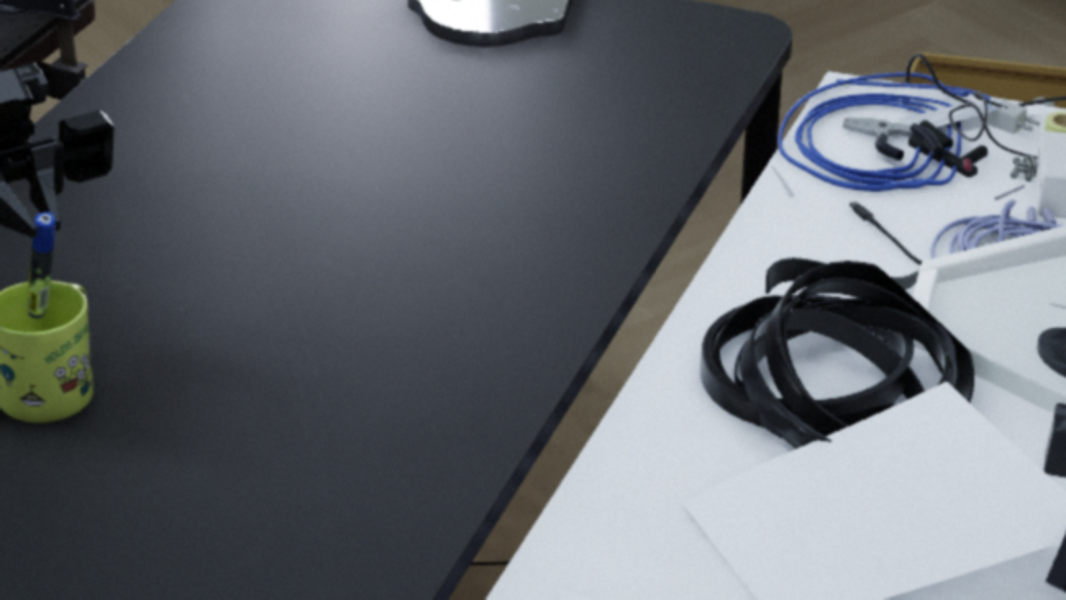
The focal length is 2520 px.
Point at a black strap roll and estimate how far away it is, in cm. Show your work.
Pixel: (801, 425)
Opposite edges: (700, 380), (932, 314)
Size in pixels = √((932 − 700)² + (380 − 314)²) = 241 px
Physical size ≈ 23.0 cm
Distance from the camera = focal length × physical size / size in pixels = 2520 × 23.0 / 241 = 240.5 cm
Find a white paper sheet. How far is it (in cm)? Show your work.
Pixel: (781, 536)
Opposite edges: (725, 557), (1024, 454)
Size in pixels = √((1024 − 725)² + (557 − 454)²) = 316 px
Physical size ≈ 27.5 cm
Distance from the camera = focal length × physical size / size in pixels = 2520 × 27.5 / 316 = 219.3 cm
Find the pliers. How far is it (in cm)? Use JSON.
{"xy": [892, 128], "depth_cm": 274.8}
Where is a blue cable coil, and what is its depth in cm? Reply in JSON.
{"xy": [886, 181], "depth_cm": 265.5}
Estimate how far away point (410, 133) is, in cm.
267.7
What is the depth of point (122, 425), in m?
2.215
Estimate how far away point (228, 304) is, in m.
2.386
